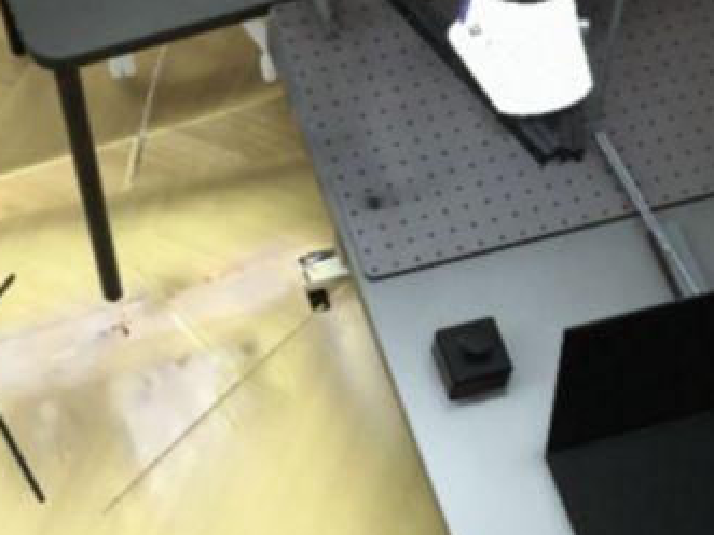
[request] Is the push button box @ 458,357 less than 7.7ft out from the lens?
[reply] yes
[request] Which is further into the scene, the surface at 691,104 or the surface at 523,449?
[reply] The surface at 691,104 is the more distant one.
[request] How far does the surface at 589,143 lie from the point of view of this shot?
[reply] Looks like 6.1ft.
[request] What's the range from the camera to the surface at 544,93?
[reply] Depth: 6.0ft.
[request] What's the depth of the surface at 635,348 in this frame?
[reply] 5.0ft.
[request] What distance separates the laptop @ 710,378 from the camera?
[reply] 5.3ft or so.
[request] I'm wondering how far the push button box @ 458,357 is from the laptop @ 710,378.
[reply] Around 1.0ft.
